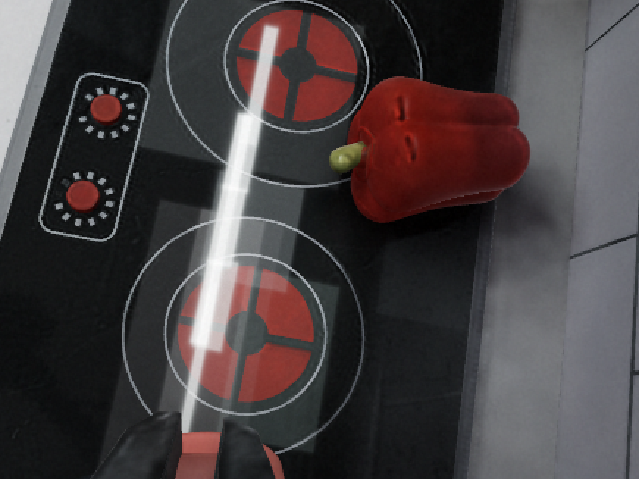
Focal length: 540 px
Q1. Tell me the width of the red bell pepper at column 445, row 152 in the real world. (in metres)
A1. 0.048

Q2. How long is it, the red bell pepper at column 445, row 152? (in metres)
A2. 0.070

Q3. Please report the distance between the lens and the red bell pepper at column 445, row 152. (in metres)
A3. 0.175

